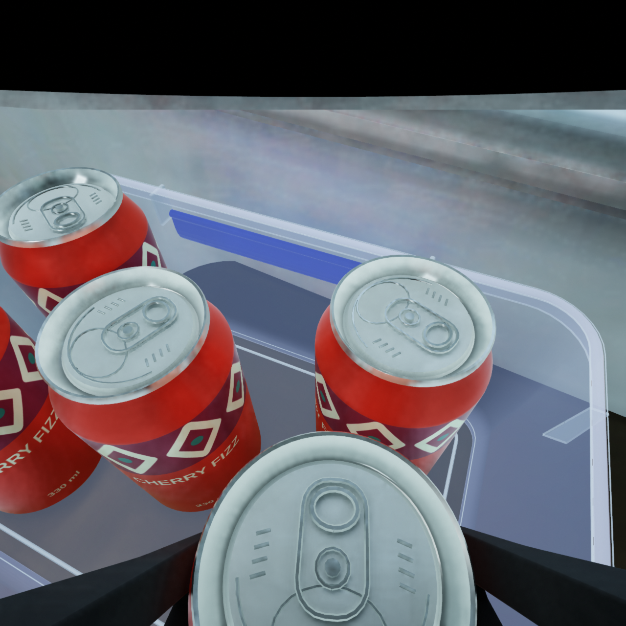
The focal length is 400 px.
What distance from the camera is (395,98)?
1.6 cm

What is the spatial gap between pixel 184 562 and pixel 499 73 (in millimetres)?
103

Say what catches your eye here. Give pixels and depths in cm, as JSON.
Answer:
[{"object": "red can", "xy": [419, 363], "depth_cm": 12.5}]

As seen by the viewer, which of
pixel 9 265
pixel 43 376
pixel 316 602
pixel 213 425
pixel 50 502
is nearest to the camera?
pixel 316 602

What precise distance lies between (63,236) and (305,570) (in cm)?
15.0

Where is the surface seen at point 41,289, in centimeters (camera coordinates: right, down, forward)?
(-11.6, -1.0, 17.0)

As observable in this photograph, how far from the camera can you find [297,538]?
0.273 feet

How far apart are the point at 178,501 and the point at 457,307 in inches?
5.82

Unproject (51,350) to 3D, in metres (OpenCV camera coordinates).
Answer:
(-0.085, 0.012, 0.129)

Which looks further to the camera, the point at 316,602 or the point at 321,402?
the point at 321,402

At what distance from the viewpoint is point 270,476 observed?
0.309ft

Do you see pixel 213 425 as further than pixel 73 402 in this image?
Yes

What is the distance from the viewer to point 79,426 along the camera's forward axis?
0.12 m

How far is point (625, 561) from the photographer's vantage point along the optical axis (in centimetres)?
19.2

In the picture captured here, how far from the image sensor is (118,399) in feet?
0.37

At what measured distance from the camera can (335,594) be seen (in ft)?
0.26

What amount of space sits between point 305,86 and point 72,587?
0.08m

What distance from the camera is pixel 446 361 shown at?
12.5cm
